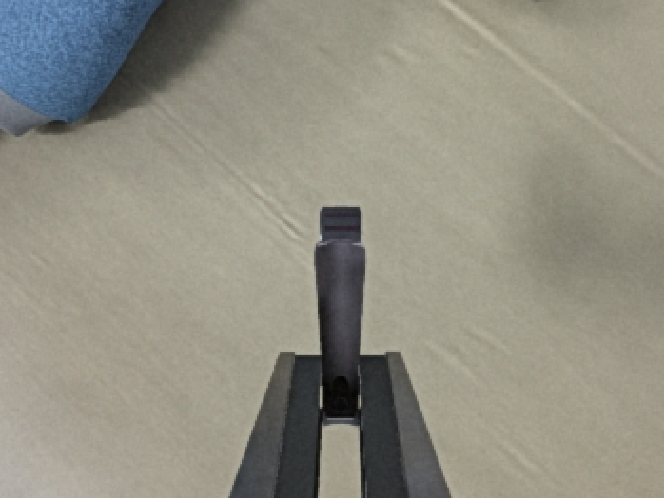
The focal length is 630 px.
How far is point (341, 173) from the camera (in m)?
0.329
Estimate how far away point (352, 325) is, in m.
0.171
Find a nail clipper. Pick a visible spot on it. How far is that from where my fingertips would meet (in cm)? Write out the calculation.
Where the fingertips would meet: pixel (340, 391), depth ≈ 17.8 cm
Nail clipper: pixel (332, 261), depth ≈ 16.5 cm
Ahead = object depth - fingertip depth = 16.5 - 17.8 = -1.3 cm
Right of the fingertips ≈ -0.2 cm
Down from the fingertips ≈ -3.8 cm
Total distance = sqrt(ahead^2 + right^2 + down^2) = sqrt((-1.3)^2 + (-0.2)^2 + (-3.8)^2) = 4.0 cm
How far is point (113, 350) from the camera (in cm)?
31.0
